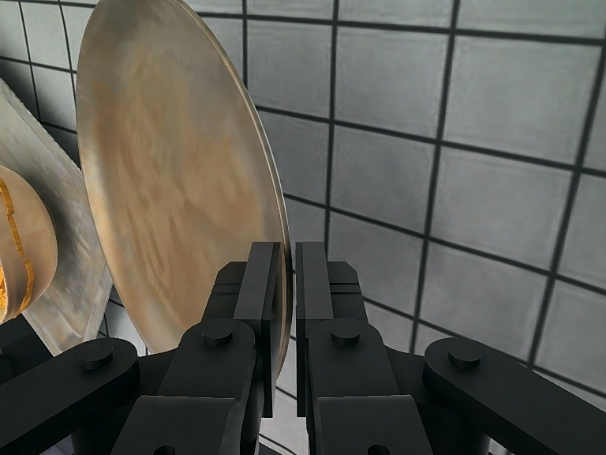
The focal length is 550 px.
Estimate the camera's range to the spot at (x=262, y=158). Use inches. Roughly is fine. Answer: 6
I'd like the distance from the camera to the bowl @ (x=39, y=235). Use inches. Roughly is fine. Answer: 14
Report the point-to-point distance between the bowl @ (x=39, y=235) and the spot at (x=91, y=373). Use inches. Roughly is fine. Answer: 12
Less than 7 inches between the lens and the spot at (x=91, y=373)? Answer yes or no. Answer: Yes.
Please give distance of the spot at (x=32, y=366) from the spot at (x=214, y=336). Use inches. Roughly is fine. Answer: 24
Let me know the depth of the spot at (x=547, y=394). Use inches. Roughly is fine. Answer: 3
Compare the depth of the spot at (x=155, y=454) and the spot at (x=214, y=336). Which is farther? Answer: spot at (x=214, y=336)
